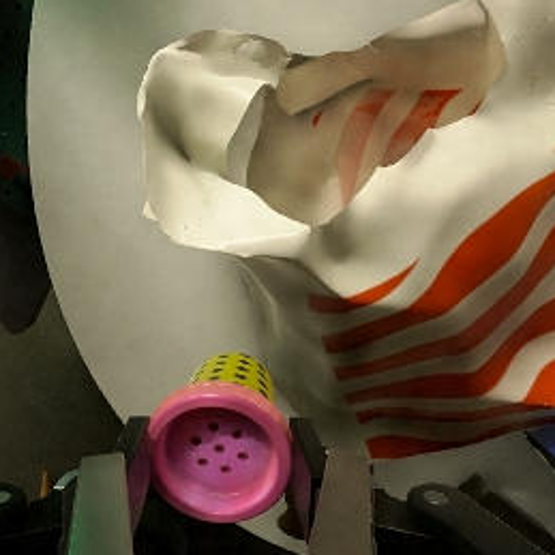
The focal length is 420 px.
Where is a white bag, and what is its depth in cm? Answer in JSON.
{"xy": [485, 170], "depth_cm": 24.2}
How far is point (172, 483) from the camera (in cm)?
14.6
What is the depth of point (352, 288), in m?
0.243
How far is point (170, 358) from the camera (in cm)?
42.3
